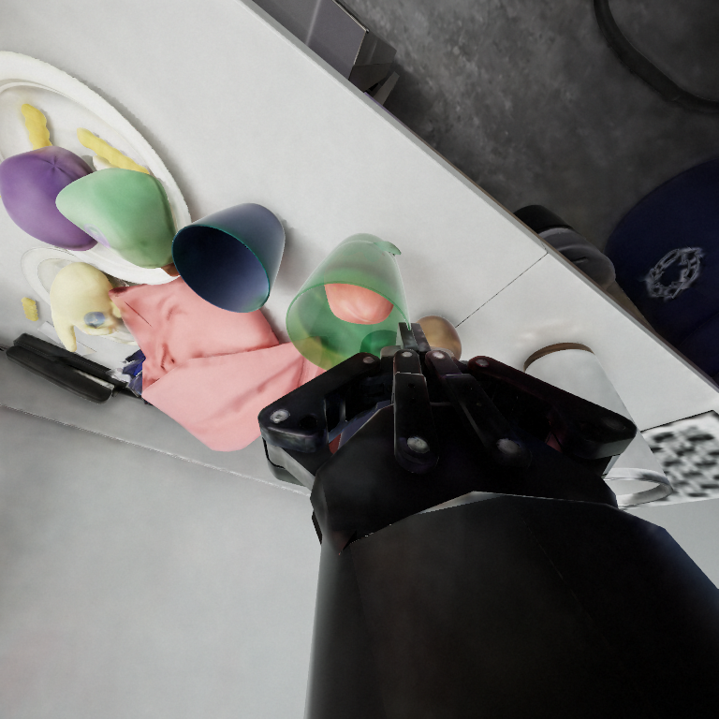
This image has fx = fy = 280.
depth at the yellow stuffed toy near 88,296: 0.304 meters
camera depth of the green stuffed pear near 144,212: 0.218 meters
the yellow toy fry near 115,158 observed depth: 0.234 meters
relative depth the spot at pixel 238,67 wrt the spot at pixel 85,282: -0.106 meters
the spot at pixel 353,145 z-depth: 0.213 meters
